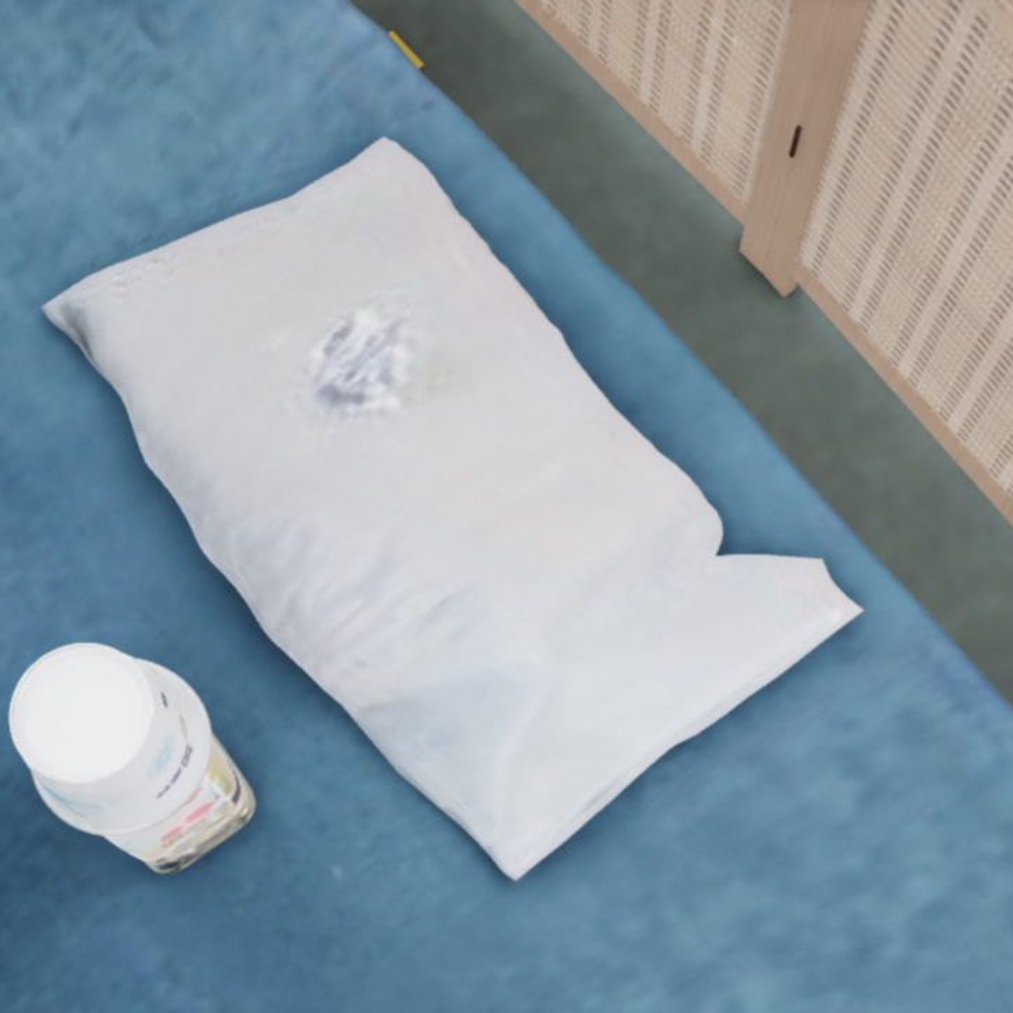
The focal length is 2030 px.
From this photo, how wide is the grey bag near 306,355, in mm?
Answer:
203
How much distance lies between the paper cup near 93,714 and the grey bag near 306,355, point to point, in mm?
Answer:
270
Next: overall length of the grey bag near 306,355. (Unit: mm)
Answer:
352
